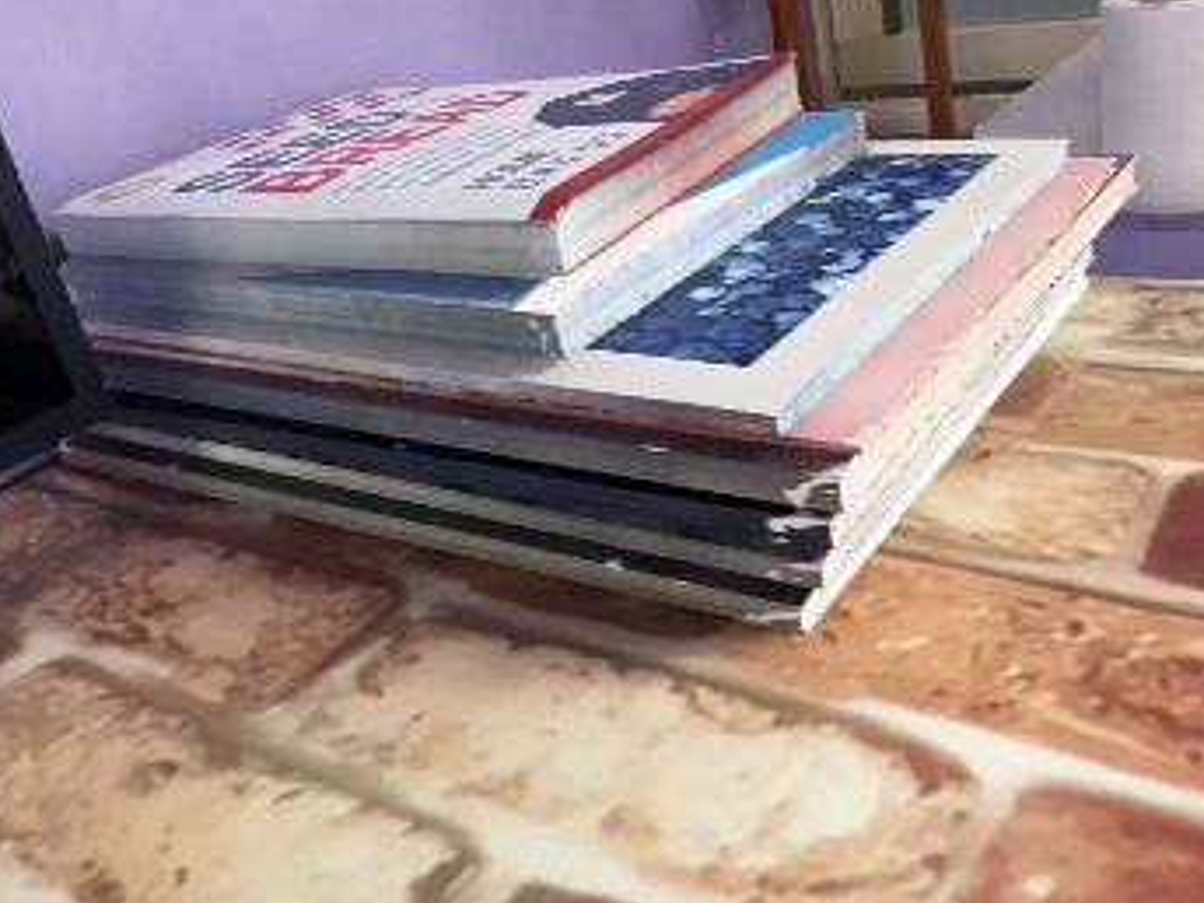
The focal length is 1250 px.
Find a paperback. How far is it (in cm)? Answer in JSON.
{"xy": [586, 155], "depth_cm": 35.7}
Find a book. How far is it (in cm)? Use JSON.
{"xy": [743, 467], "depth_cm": 27.8}
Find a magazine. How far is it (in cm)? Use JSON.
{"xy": [827, 295], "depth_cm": 32.2}
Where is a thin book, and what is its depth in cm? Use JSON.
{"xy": [764, 561], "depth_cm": 28.3}
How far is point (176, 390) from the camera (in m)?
0.399
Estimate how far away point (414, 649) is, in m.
0.304
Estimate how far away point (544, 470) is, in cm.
31.6
